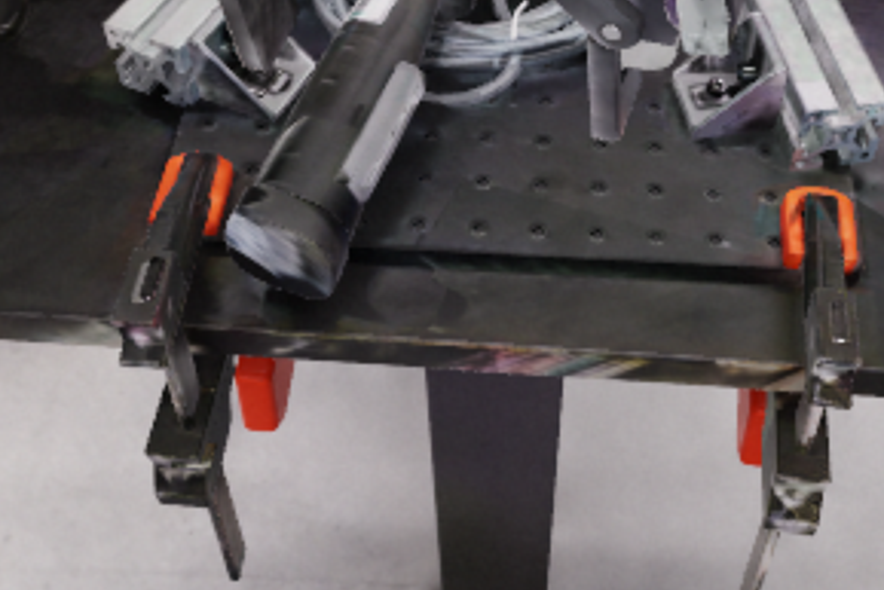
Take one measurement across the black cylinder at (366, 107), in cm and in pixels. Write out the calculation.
True span ≈ 4.7 cm
Edge pixels: (309, 79), (406, 127)
Span in the image = √((406 − 309)² + (127 − 79)²) = 108 px
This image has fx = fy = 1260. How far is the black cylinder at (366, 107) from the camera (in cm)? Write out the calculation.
Distance from the camera = focal length × true span ÷ span in the image = 1260 × 4.7 ÷ 108 = 54.8 cm
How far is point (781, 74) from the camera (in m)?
0.553
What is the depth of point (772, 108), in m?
0.569
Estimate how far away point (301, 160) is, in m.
0.508
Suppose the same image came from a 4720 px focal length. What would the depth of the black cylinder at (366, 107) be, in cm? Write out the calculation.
Distance from the camera = focal length × true span ÷ span in the image = 4720 × 4.7 ÷ 108 = 205.4 cm
